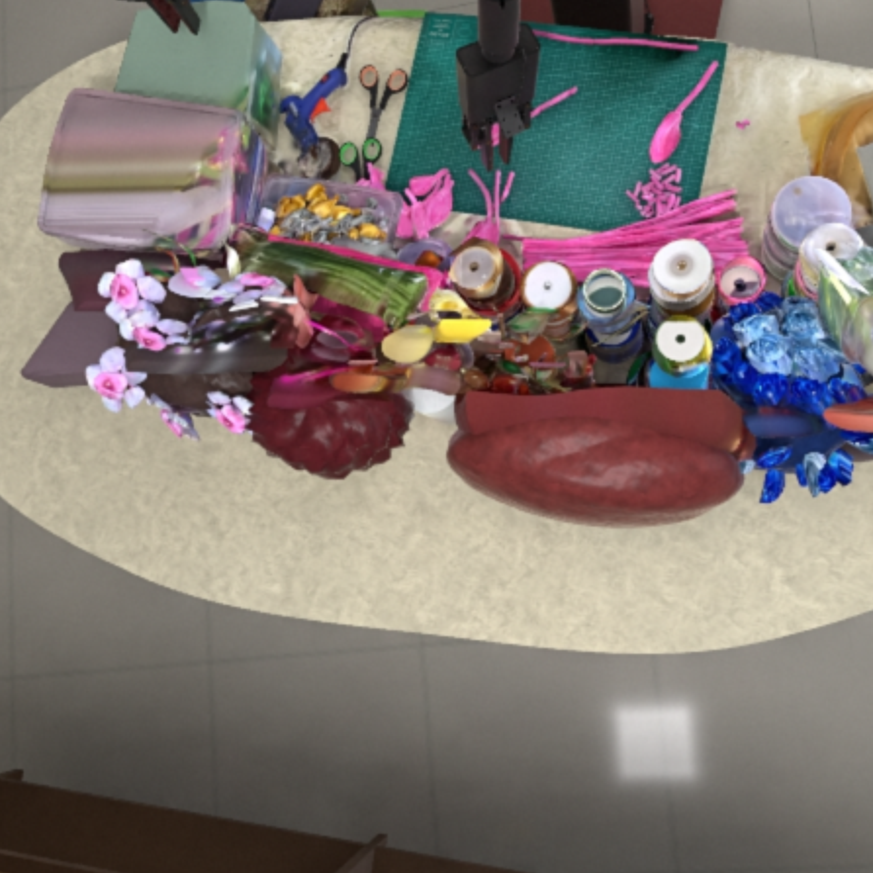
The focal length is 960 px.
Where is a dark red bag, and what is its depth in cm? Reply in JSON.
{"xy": [505, 455], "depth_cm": 108.3}
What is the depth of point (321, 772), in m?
2.064
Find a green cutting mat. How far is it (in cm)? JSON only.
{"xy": [619, 110], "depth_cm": 136.8}
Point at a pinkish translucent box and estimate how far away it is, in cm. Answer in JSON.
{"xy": [153, 143], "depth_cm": 131.6}
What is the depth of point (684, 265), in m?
1.092
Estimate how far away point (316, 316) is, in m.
1.202
